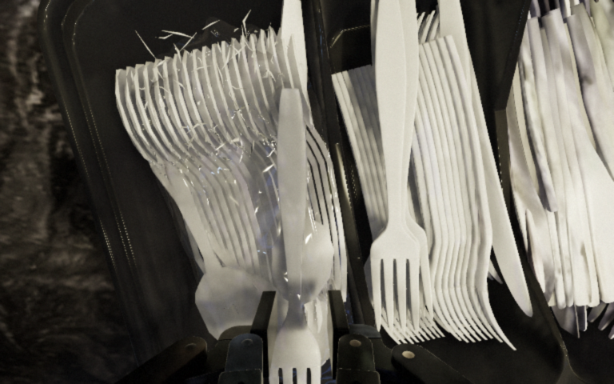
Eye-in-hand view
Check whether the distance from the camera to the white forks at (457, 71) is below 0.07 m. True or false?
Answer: false
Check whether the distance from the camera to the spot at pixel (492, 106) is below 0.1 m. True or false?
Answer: false
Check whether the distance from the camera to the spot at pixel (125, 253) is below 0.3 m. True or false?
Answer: true
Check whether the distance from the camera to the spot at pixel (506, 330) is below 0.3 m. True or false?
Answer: true
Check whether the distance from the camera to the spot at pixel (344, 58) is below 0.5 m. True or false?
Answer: true
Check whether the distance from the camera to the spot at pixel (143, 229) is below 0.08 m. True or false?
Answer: false
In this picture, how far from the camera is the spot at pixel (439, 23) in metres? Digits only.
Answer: 0.176
